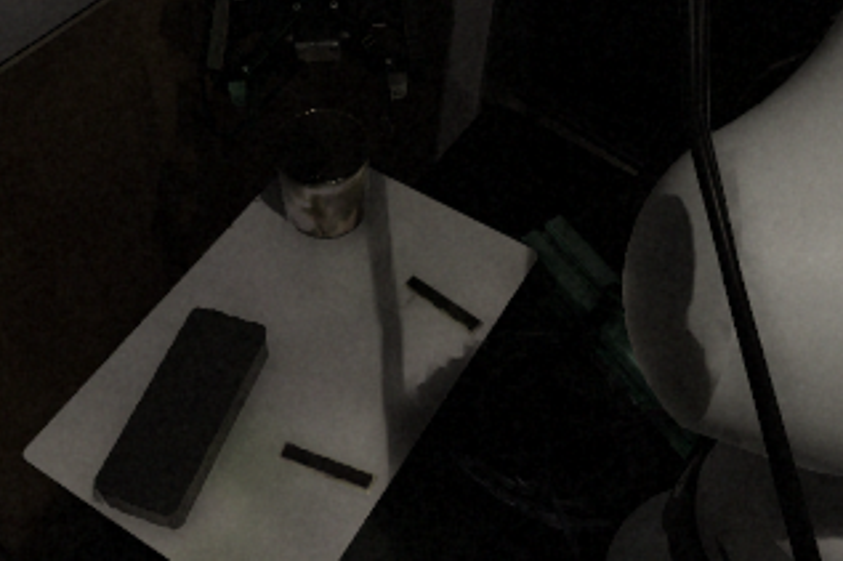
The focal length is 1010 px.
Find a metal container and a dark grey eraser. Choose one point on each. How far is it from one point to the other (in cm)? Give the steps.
Metal container: at (309, 150), depth ≈ 72.2 cm
Dark grey eraser: at (171, 421), depth ≈ 59.4 cm
Difference in the image plane ≈ 17.5 cm
Depth difference = 72.2 - 59.4 = 12.8 cm
Total distance = √(difference in the image plane² + depth difference²) = √(17.5² + 12.8²) = 21.7 cm
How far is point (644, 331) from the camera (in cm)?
30.4
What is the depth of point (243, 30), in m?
0.709
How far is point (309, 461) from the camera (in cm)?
60.8
